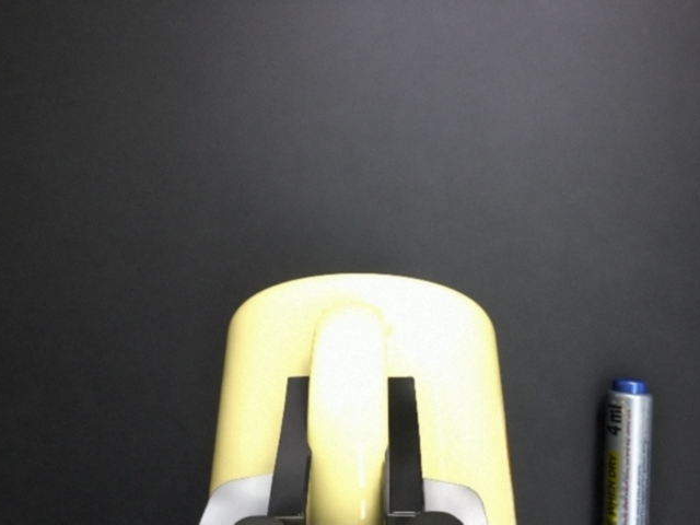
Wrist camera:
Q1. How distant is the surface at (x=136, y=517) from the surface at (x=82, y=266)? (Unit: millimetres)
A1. 107

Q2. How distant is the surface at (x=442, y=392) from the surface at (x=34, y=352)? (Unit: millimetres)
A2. 191

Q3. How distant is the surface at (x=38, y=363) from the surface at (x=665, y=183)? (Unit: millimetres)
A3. 278

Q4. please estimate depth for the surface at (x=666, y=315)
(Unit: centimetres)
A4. 27.9

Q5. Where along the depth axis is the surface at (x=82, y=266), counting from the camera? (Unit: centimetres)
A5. 28.3

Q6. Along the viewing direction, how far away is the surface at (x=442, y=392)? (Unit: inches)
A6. 6.7

